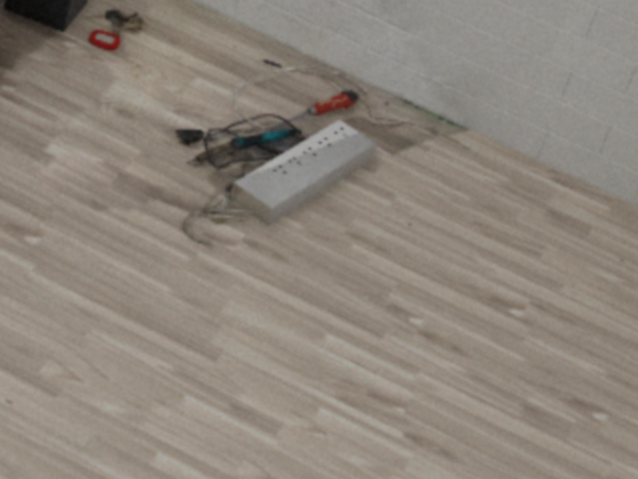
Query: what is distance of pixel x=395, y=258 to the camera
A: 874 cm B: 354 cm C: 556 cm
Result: B
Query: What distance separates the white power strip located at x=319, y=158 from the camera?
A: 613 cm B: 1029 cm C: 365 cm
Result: C
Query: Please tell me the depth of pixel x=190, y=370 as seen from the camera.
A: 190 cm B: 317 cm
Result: B
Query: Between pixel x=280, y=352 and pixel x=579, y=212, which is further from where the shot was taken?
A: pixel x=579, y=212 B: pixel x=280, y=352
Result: A
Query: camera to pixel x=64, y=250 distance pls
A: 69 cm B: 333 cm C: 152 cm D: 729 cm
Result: B
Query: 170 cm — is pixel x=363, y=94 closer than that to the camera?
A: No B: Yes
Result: A
